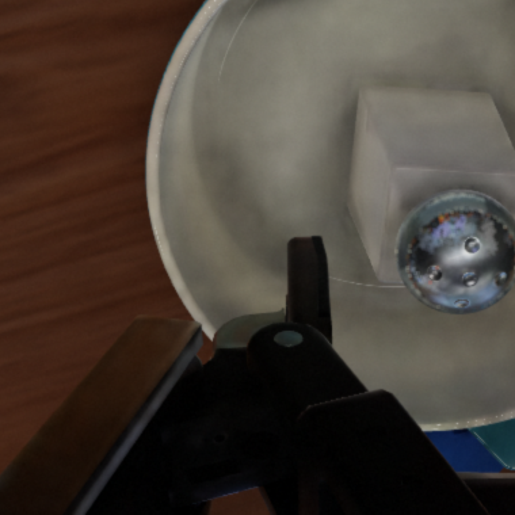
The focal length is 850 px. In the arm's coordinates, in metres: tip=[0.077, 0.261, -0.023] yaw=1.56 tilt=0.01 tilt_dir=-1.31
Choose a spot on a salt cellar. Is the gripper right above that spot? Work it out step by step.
Salt cellar: pixel (420, 152)
Where the gripper would land: (435, 240)
Gap right in the image: about -0.002 m
Gap up in the image: about 0.018 m
Image right, in the arm's axes = (cos(yaw), sin(yaw)) = (cos(1.56), sin(1.56)) = (0.011, 1.000)
Image up, in the arm's axes = (-sin(yaw), cos(yaw)) = (-1.000, 0.011)
Move = gap right * image right + gap up * image up = -0.002 * (0.011, 1.000) + 0.018 * (-1.000, 0.011) = (-0.018, -0.002) m
New position = tip + move = (0.077, 0.261) + (-0.018, -0.002) = (0.059, 0.259) m
Length of the move = sqrt((-0.018)^2 + (-0.002)^2) = 0.018 m
Lined up (within 0.02 m)? 0.018 < 0.02, so yes
